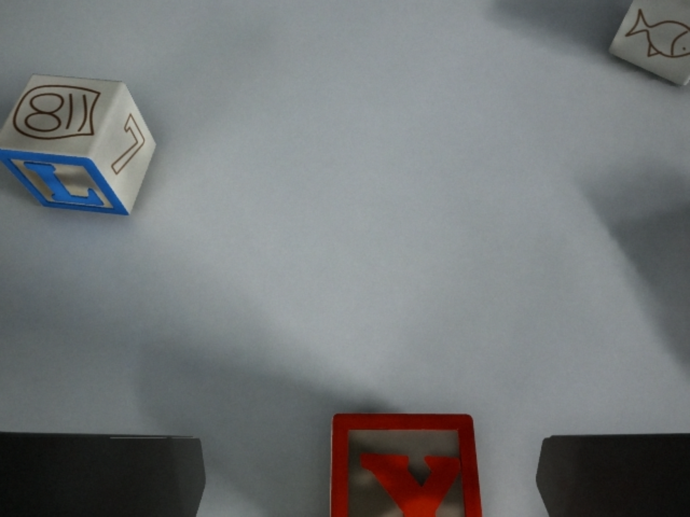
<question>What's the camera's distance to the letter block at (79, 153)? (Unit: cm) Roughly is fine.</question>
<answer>Depth: 15 centimeters.</answer>
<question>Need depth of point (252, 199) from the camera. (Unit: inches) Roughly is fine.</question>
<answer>7 inches, roughly.</answer>
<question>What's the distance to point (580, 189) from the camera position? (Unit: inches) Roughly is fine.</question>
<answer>7 inches, roughly.</answer>
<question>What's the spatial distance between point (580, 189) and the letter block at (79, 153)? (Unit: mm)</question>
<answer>153 millimeters or so.</answer>
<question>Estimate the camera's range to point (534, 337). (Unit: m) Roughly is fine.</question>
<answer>Approximately 0.15 meters.</answer>
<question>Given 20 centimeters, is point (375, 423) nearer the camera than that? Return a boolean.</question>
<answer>true</answer>
